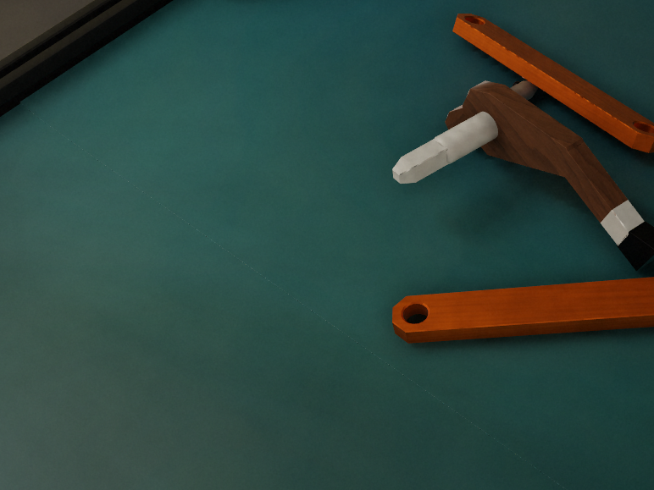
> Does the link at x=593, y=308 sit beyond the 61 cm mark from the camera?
no
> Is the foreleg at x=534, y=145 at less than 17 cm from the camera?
no
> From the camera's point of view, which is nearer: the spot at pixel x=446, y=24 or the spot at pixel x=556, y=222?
the spot at pixel x=556, y=222
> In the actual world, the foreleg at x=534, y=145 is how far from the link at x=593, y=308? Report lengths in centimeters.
5.7 cm
